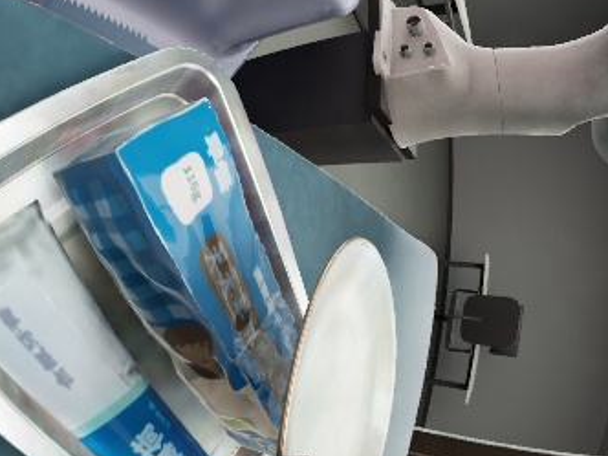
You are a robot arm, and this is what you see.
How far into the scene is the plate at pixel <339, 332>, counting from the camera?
about 15.0 cm
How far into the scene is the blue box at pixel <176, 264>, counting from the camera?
about 11.1 cm
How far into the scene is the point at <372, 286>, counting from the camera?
about 17.6 cm
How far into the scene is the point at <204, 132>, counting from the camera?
about 12.9 cm
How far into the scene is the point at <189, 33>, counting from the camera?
about 37.0 cm
